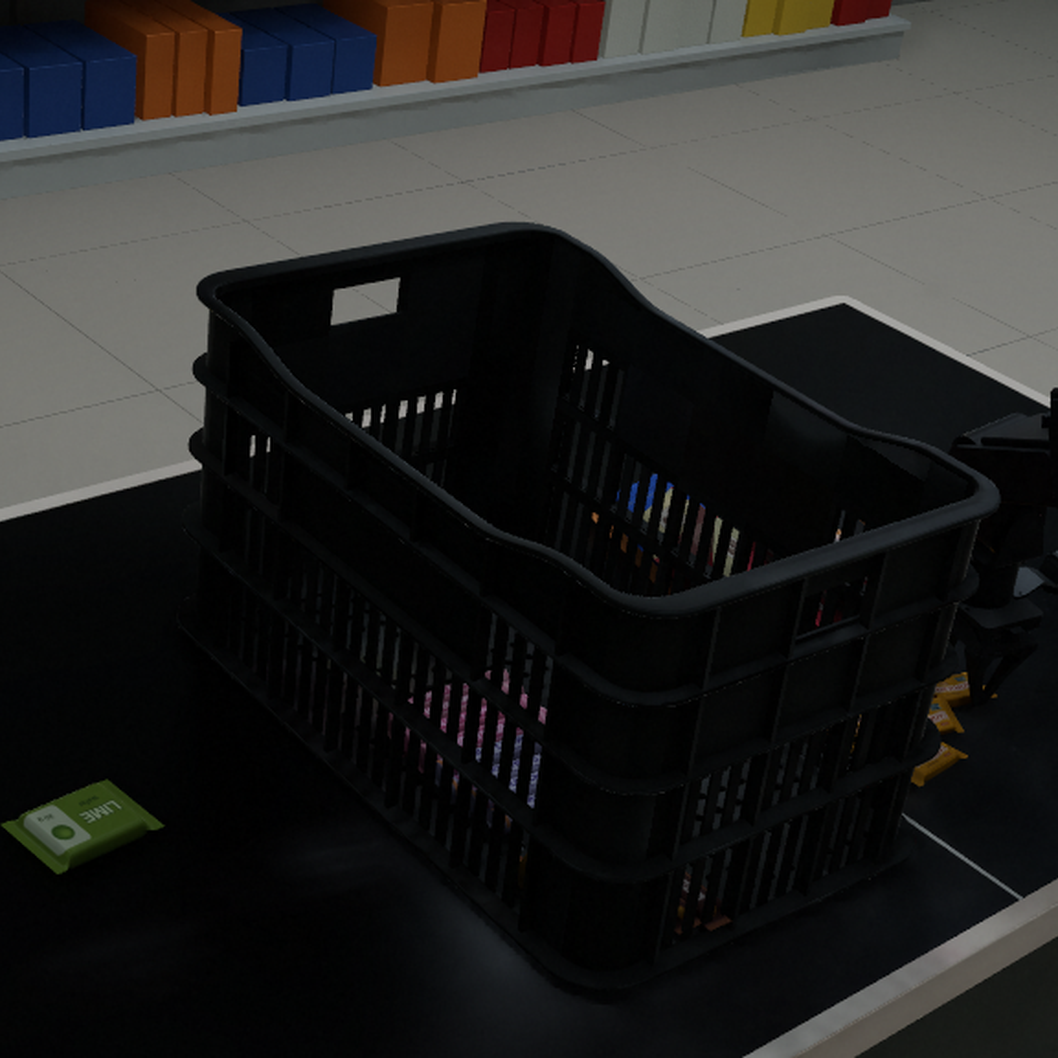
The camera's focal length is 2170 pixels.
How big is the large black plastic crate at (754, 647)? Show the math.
Physical span ~ 62.9 cm
Edge pixels: (205, 398), (903, 804)
Apparent span = sqrt((903 - 205)**2 + (804 - 398)**2) = 807 px
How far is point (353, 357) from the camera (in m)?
1.865
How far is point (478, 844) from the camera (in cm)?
159.3
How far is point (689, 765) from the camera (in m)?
1.459
